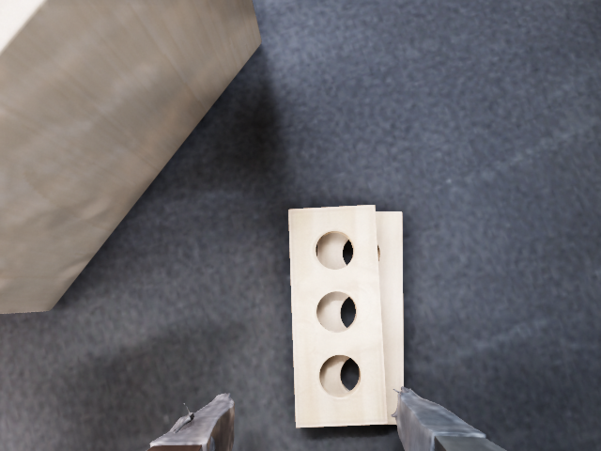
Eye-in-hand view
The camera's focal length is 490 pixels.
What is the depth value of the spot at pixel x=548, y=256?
about 16.6 centimeters
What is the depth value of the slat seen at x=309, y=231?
about 15.9 centimeters
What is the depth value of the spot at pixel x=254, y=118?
about 17.6 centimeters
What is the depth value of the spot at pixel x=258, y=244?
about 17.0 centimeters
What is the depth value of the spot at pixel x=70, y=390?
about 16.5 centimeters
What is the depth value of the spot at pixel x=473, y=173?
about 17.1 centimeters
